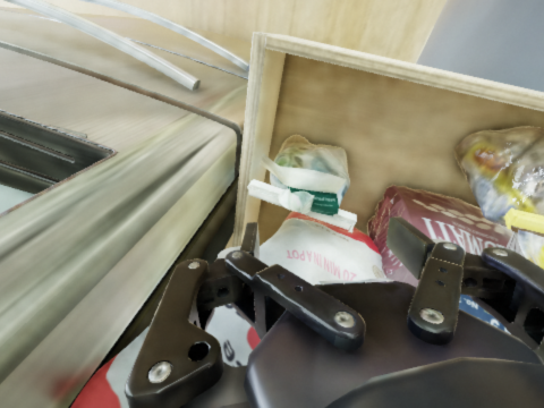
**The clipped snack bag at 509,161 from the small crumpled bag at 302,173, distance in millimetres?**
189 millimeters.

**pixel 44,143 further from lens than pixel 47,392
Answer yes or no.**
Yes.

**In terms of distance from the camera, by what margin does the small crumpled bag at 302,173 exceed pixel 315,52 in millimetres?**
36 millimeters.

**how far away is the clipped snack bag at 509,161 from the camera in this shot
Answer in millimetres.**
211 millimeters.

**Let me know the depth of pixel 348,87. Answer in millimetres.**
246 millimeters.

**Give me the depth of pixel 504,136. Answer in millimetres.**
219 millimeters.

